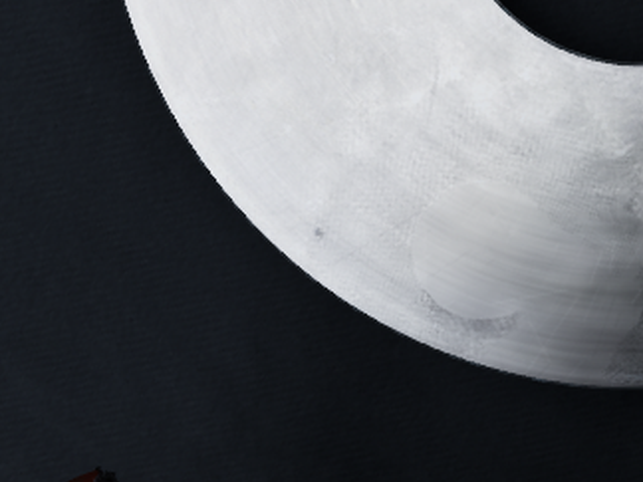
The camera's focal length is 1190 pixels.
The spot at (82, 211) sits 19.6 centimetres from the camera.
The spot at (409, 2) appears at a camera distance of 15.1 centimetres.
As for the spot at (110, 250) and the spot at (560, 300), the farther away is the spot at (110, 250).
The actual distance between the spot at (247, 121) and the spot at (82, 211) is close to 5.0 centimetres.
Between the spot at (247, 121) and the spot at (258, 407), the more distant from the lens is the spot at (258, 407).
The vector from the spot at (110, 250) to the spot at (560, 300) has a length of 7.8 centimetres.
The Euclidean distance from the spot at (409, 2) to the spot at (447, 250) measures 3.2 centimetres.
